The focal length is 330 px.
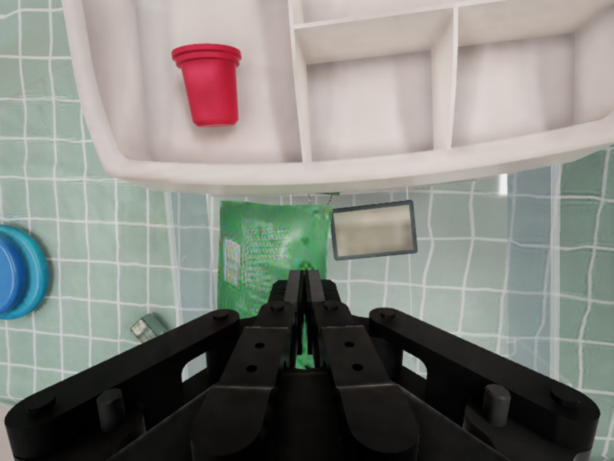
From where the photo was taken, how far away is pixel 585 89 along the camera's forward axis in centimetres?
13.3

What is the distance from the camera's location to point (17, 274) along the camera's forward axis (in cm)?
37.8

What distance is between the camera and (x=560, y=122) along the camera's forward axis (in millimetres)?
142

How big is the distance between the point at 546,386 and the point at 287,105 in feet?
0.46

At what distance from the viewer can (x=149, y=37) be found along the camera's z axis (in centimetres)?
16.3

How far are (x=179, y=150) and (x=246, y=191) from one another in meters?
0.04

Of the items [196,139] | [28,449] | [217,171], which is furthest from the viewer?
[196,139]

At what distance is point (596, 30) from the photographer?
12.6 centimetres

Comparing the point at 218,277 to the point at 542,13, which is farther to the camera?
the point at 218,277

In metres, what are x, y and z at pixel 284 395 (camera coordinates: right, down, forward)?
(-0.005, 0.037, 0.074)

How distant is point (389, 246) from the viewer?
20.2cm

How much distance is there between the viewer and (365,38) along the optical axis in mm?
132

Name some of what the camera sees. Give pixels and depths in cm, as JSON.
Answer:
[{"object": "teal disc", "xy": [32, 283], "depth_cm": 39.1}, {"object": "small box", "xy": [352, 234], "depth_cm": 20.4}]

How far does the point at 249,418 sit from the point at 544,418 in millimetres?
61

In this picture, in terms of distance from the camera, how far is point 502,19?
124 millimetres

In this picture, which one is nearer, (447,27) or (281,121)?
(447,27)

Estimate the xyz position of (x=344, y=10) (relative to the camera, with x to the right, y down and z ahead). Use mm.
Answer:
(17, -100, 150)
